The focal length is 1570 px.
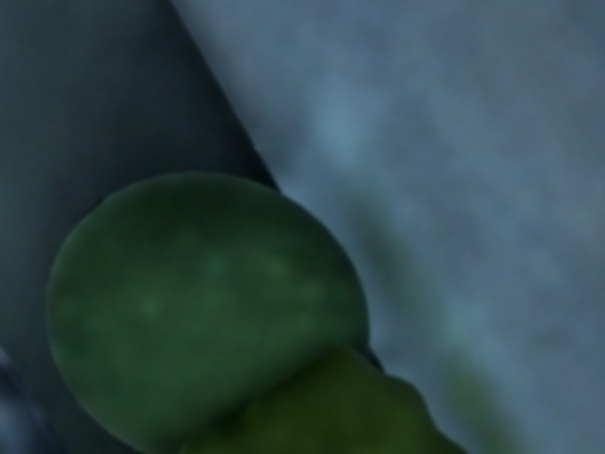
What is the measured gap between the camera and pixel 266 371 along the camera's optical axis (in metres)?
0.169

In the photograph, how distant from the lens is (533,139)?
0.123 metres

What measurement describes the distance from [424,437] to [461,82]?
0.167 feet

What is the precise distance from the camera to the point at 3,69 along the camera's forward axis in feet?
0.702

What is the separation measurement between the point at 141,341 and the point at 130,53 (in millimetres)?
60

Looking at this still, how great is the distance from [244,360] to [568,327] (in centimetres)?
4.4

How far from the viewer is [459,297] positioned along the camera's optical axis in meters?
0.160

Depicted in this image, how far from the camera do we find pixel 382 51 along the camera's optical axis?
0.148 metres

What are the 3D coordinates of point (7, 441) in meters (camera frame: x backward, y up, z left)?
(-0.193, -0.026, 0.036)

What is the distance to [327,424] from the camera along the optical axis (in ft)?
0.538

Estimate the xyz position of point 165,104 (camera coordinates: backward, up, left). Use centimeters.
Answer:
(-21.3, 1.7, 1.9)

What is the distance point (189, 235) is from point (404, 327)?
0.100ft

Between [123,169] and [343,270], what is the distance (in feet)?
0.147

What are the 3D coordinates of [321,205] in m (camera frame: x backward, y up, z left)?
(-0.195, 0.003, -0.002)

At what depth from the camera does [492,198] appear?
0.138 meters

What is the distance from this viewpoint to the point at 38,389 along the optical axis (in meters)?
0.198

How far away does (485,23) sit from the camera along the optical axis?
4.80 inches
